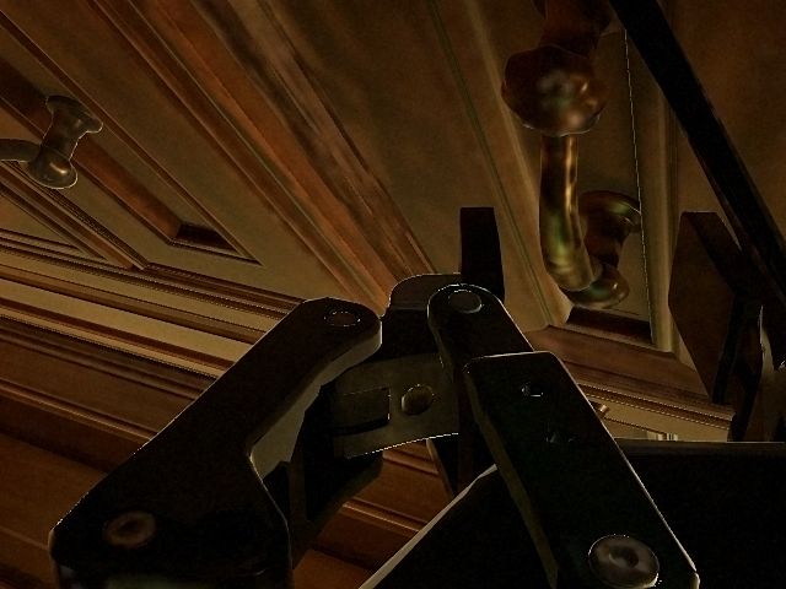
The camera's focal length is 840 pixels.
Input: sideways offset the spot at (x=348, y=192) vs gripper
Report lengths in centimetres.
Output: 5.4 left
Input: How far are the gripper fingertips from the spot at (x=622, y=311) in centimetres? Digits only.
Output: 11.4
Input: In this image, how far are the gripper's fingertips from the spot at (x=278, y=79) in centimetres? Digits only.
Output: 8.3
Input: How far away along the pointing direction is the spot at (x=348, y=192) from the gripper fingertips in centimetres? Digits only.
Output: 7.4
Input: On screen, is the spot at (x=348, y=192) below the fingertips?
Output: no
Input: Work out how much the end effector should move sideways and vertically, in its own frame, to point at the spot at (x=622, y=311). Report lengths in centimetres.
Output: 3.3 right; 6.1 down
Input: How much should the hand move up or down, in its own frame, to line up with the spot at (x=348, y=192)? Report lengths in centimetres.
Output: 1.5 down
